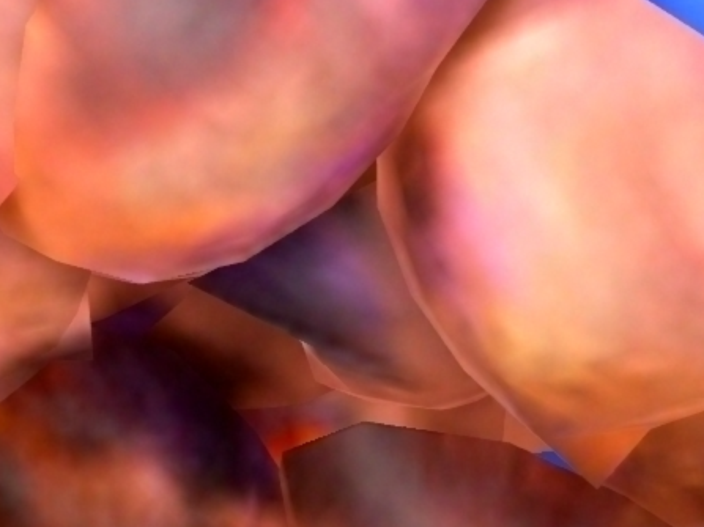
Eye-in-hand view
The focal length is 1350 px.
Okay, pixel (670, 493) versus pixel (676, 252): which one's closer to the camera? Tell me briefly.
Going with pixel (676, 252).
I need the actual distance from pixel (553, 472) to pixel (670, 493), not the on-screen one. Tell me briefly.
0.3 inches or so.
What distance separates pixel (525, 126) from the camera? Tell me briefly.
Approximately 3.0 inches.
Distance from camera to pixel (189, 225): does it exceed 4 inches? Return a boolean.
false
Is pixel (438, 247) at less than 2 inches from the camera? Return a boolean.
false
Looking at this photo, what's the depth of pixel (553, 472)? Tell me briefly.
About 3.9 inches from the camera.
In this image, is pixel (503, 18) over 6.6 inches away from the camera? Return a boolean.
false
